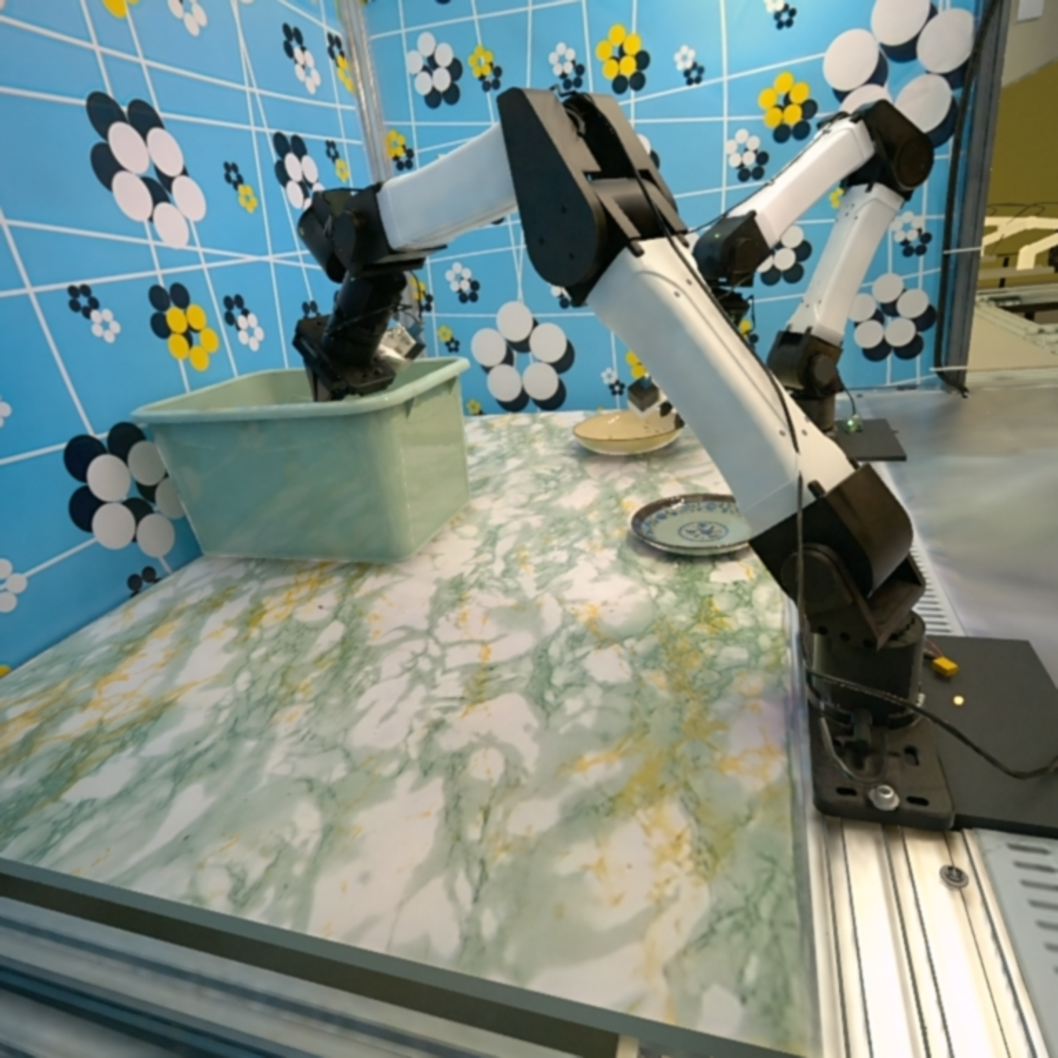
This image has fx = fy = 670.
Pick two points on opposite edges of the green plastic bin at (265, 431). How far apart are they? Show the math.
True size ~ 35.7 cm
Edges: (171, 478), (466, 456)
Size in the image = sqrt((466 - 171)**2 + (478 - 456)**2) = 296 px
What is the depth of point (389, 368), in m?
0.747
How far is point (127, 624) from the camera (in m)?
0.709
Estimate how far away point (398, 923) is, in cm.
35.1
